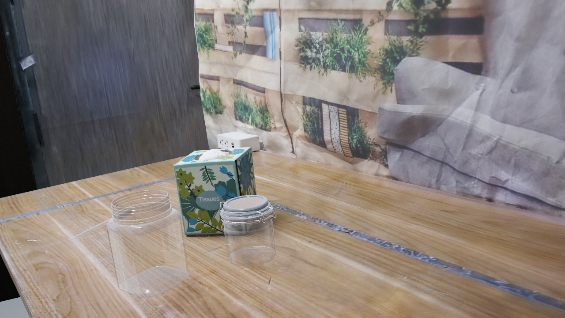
lens-to-surface at (382, 77) distance = 1.049 m.
lens-to-clear container seen at (242, 246) distance = 0.759 m.
lens-to-surface at (297, 206) distance = 1.015 m.
